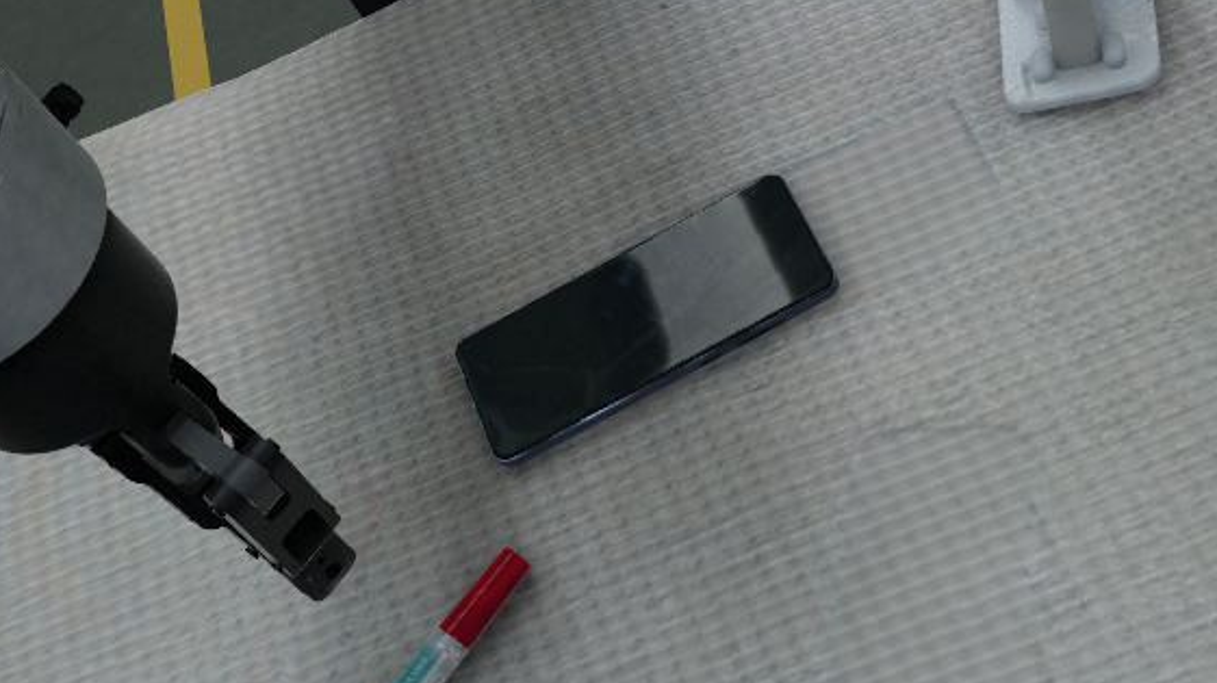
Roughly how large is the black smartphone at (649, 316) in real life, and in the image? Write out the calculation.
Actual span: about 16.5 cm
Edge pixels: (475, 410), (811, 229)
Span in the image = sqrt((811 - 475)^2 + (410 - 229)^2) = 382 px
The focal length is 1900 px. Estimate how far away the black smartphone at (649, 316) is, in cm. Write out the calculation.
Depth = focal length * actual span / span in the image = 1900 * 16.5 / 382 = 82.1 cm
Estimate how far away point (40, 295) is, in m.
0.50
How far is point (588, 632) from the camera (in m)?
0.76
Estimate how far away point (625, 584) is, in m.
0.77
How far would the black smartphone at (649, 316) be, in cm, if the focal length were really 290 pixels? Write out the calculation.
Depth = focal length * actual span / span in the image = 290 * 16.5 / 382 = 12.5 cm
